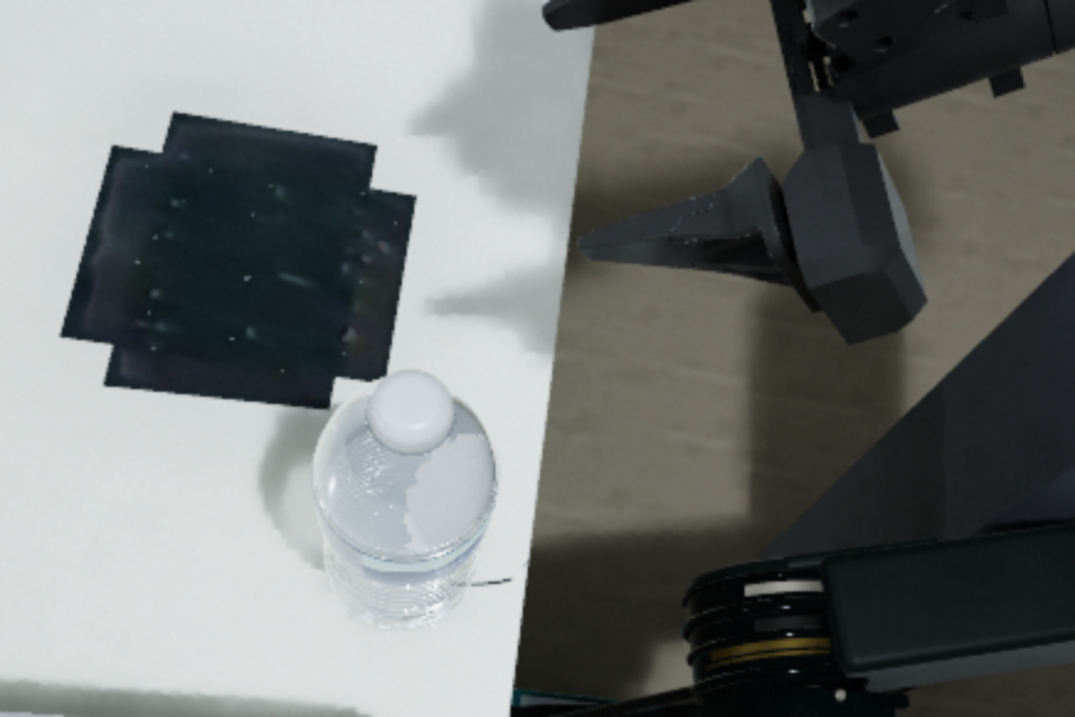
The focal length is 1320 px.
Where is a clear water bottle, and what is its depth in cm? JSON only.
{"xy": [380, 535], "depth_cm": 44.5}
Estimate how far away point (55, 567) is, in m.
0.567
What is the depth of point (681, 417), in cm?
154.3
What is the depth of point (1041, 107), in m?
1.818
